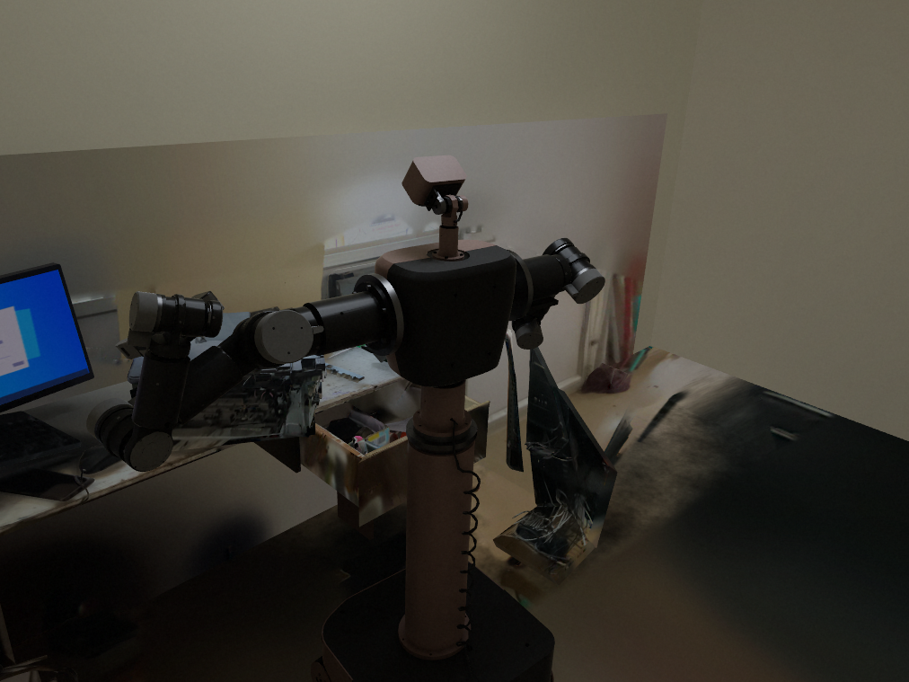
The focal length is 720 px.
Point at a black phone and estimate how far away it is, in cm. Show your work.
Pixel: (73, 485)
Opposite edges: (1, 477), (83, 490)
Span in pixels = √((83 - 1)² + (490 - 477)²) = 83 px
Actual span ≈ 18.0 cm
Distance = focal length × actual span / span in pixels = 720 × 18.0 / 83 = 156.1 cm
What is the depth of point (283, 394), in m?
1.685
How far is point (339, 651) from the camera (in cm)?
184.1
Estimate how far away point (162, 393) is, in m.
1.129
